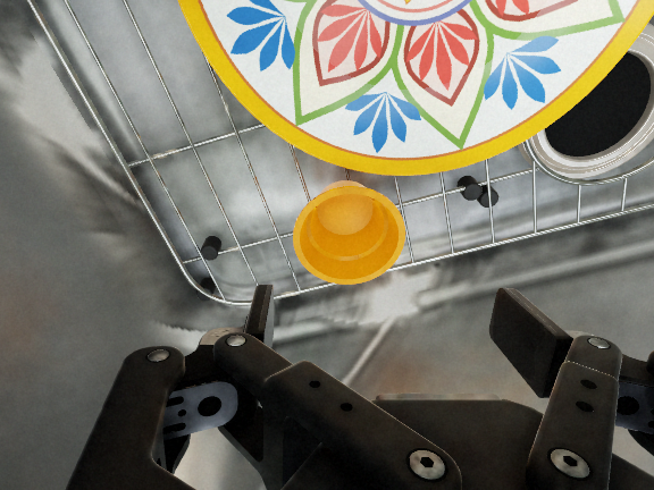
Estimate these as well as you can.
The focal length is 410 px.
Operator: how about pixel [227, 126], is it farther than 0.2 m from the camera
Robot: yep
